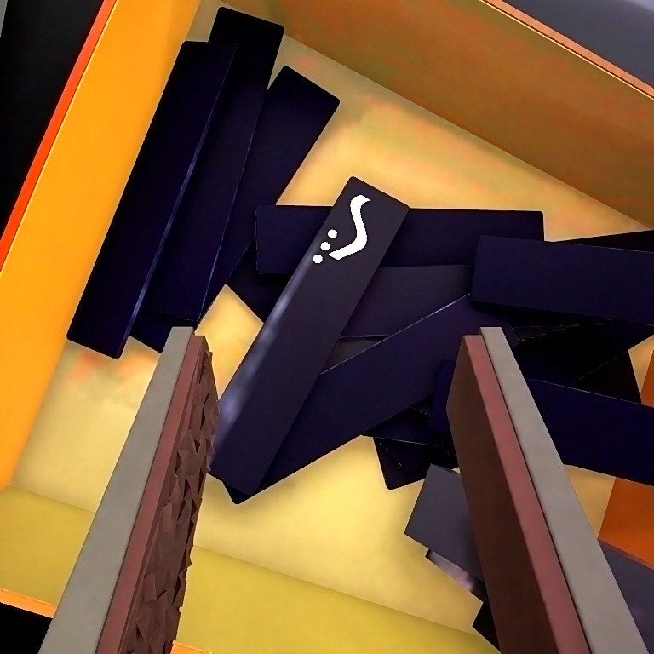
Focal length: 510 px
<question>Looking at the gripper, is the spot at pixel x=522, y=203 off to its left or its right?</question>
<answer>right</answer>
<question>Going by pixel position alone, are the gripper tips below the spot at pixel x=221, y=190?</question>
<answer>yes</answer>
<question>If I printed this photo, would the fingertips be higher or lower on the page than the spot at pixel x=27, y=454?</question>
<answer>higher</answer>
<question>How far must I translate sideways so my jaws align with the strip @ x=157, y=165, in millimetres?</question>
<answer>left by 56</answer>
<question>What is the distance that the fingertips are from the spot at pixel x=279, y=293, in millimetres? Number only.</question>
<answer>86</answer>
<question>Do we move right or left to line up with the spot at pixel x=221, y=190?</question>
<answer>left</answer>
